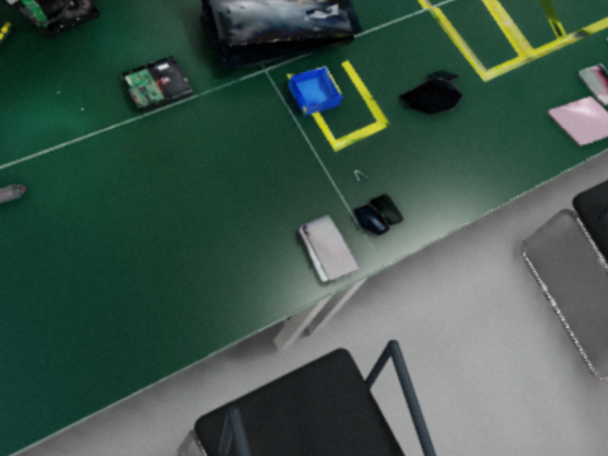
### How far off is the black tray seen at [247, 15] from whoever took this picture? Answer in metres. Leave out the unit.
2.31

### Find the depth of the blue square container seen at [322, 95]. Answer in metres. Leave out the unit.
2.36

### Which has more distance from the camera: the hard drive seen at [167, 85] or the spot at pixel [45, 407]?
hard drive seen at [167, 85]

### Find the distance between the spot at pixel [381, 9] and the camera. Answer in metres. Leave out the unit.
2.52

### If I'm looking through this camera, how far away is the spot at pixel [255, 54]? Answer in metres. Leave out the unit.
2.31

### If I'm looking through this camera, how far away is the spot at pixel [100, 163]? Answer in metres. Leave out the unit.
2.15

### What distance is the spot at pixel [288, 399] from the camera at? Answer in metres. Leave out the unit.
2.34

